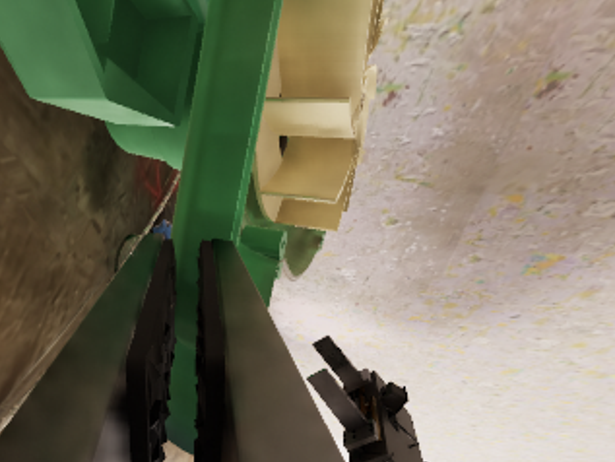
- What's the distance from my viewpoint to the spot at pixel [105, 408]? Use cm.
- About 2.3 centimeters
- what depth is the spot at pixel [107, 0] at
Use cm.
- About 8.2 centimeters
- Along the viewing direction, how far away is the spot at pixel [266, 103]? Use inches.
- About 4.5 inches
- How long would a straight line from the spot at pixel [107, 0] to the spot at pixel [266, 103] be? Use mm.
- About 49 millimeters
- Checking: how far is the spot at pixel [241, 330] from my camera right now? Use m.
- About 0.038 meters
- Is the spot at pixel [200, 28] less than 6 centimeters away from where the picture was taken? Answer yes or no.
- No
